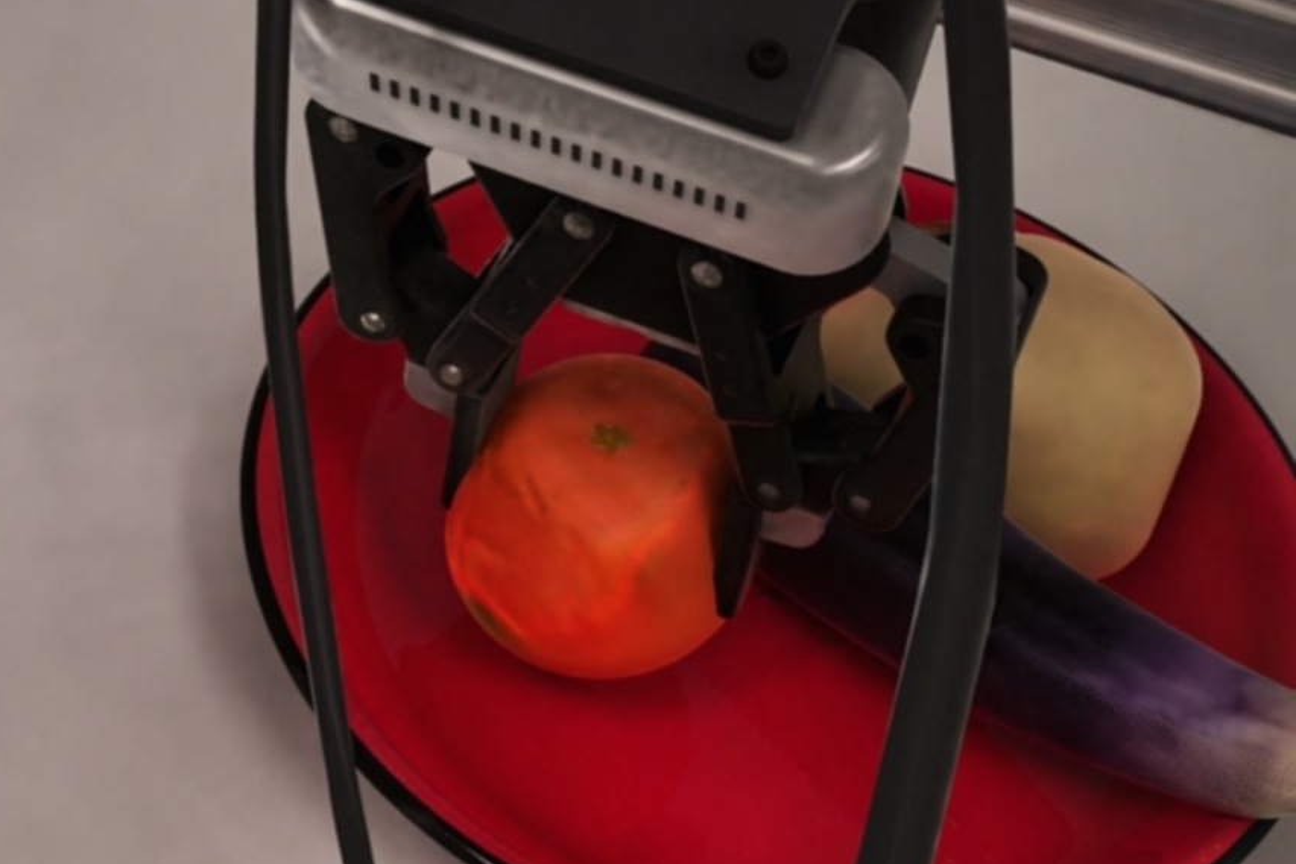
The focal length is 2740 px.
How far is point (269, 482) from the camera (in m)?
0.59
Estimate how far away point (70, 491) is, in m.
0.63
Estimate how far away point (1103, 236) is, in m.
0.72
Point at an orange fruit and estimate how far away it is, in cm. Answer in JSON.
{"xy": [631, 506], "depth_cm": 55.1}
